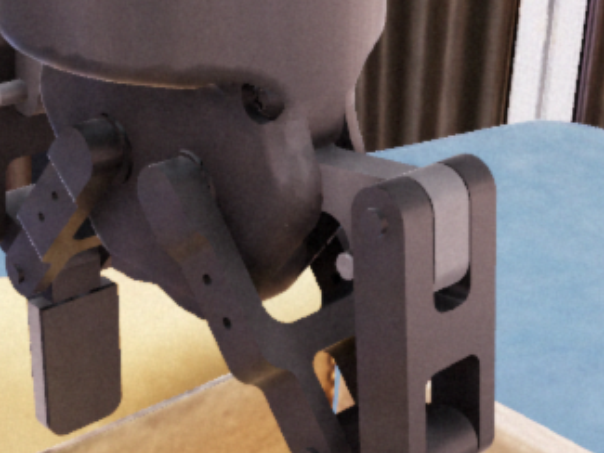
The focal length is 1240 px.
Prompt: Need to know if the point at (246, 331) is further from the camera than the point at (538, 444). Answer yes or no.
Response: no

Prompt: The point at (394, 318) to the point at (246, 331), how far, in centimeters? Number only.
Response: 3.5

Prompt: which one closer to camera, the point at (12, 379) or the point at (394, 318)?
Response: point at (394, 318)

